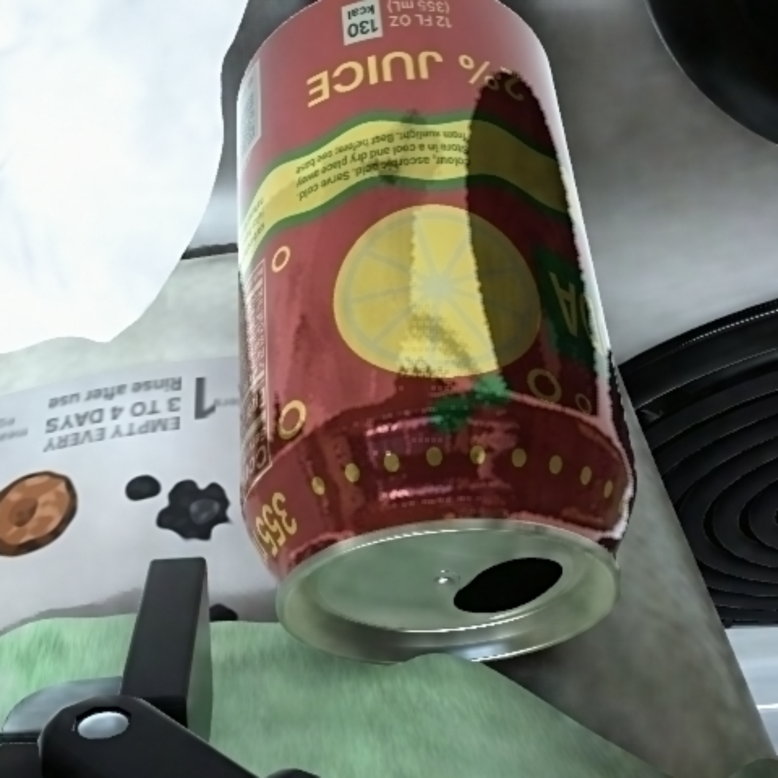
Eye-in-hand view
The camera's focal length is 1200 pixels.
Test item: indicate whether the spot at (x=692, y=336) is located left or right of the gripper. right
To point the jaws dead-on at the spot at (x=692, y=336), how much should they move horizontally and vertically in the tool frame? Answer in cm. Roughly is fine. right by 8 cm, then down by 1 cm
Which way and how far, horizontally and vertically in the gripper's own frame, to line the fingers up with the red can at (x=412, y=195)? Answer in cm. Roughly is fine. left by 1 cm, then up by 5 cm
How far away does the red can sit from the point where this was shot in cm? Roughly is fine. 20 cm
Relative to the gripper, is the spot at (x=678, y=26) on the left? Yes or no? no
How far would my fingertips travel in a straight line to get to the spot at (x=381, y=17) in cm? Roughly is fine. 11 cm
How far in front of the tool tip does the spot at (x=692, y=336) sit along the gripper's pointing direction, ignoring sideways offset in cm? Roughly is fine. 18 cm
